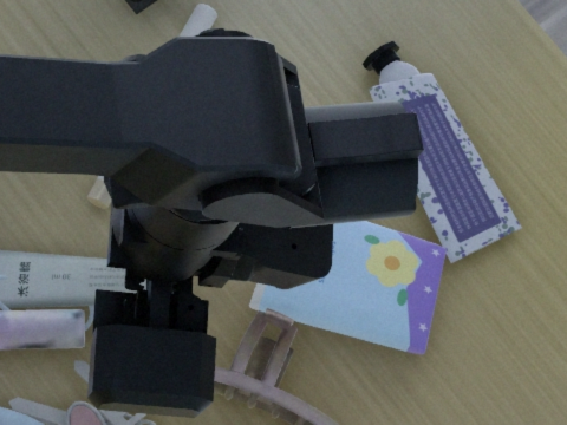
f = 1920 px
The scene depth at the brown hair clip located at [236, 384] is 106 cm.
The scene depth at pixel [424, 130] is 113 cm.
The scene depth at pixel [312, 276] is 98 cm.
The scene depth at pixel [373, 168] is 90 cm.
The scene depth at pixel [241, 230] is 95 cm.
The scene depth at pixel [240, 97] is 82 cm.
